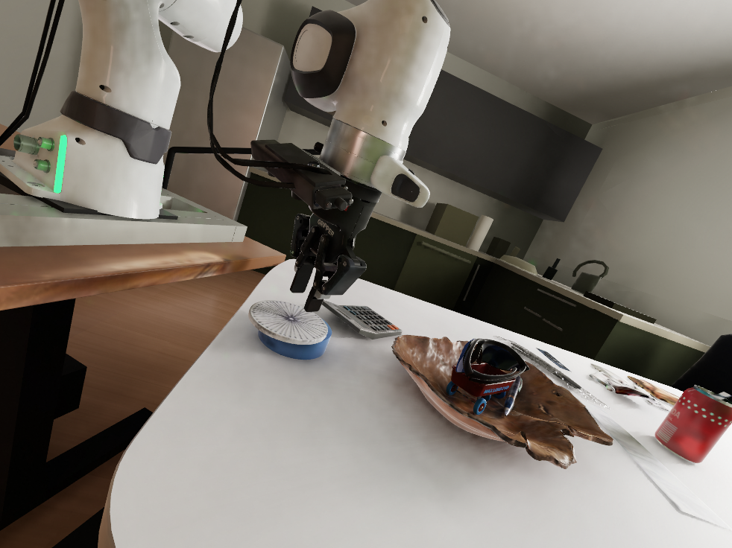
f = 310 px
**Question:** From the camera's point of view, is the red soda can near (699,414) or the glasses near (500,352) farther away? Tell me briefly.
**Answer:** The red soda can is more distant.

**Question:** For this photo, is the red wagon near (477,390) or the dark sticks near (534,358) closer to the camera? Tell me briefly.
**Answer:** Looks like the red wagon.

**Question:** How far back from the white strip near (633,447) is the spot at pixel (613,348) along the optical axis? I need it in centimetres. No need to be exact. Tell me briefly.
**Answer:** It's 111 cm farther away.

